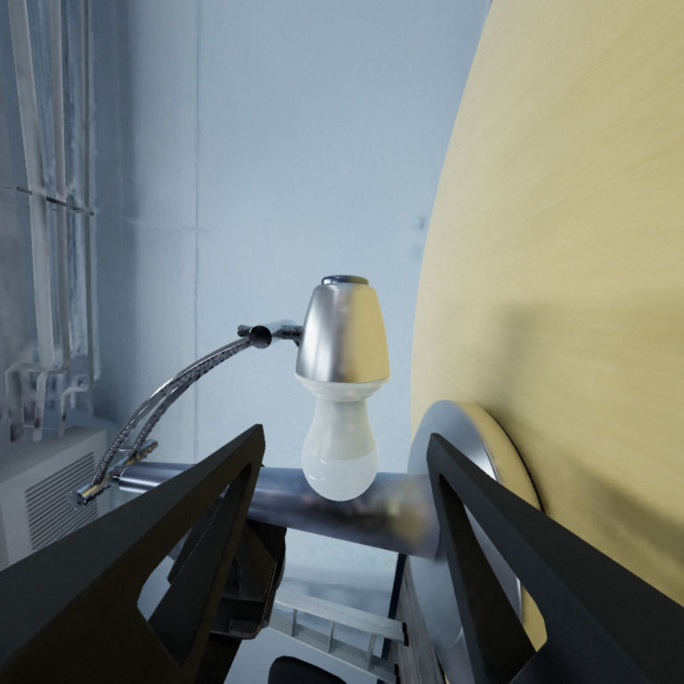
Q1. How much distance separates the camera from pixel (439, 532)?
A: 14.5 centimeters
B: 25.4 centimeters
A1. A: 14.5 centimeters

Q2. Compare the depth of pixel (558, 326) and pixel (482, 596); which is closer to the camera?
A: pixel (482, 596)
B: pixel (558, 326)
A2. A: pixel (482, 596)

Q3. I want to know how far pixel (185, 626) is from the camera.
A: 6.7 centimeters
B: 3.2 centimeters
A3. A: 6.7 centimeters

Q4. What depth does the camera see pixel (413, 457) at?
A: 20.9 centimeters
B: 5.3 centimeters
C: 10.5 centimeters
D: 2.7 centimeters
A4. A: 20.9 centimeters

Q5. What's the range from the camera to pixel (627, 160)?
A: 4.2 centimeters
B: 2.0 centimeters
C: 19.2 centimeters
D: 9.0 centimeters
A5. D: 9.0 centimeters

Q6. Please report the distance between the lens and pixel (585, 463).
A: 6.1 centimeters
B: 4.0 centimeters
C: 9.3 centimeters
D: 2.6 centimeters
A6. C: 9.3 centimeters

